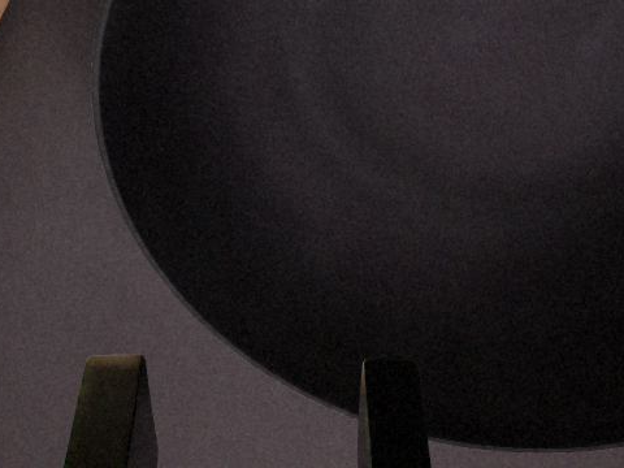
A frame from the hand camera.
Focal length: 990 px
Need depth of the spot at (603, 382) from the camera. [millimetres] From the viewpoint of this photo, the spot at (603, 382) is 258mm away.
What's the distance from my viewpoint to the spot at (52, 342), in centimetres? The range from the camera to the spot at (52, 342) is 39.9cm.
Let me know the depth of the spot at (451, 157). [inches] Measured from the camera, the spot at (451, 157) is 10.9in away.
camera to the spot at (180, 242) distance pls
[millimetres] In camera coordinates, the spot at (180, 242) has a depth of 251mm.
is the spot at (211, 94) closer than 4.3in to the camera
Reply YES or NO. NO.
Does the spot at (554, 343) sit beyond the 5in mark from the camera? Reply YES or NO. YES.
